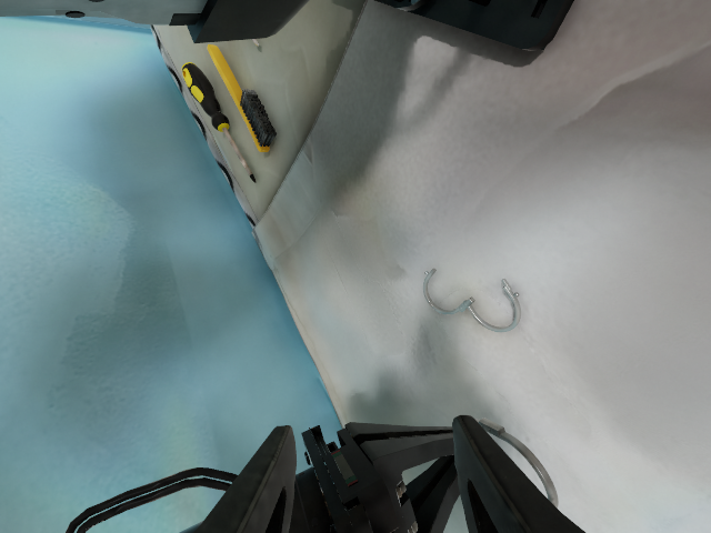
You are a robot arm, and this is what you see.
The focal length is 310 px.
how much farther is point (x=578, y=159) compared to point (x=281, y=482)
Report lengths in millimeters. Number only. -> 88
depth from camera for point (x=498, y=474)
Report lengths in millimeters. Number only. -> 67
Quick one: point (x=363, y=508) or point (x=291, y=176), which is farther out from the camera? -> point (x=291, y=176)
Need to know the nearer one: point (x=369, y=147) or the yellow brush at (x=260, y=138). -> point (x=369, y=147)
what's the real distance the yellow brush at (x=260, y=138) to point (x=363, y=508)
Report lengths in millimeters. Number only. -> 382
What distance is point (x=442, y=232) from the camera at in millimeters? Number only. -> 252
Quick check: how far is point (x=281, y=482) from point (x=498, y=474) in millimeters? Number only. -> 51
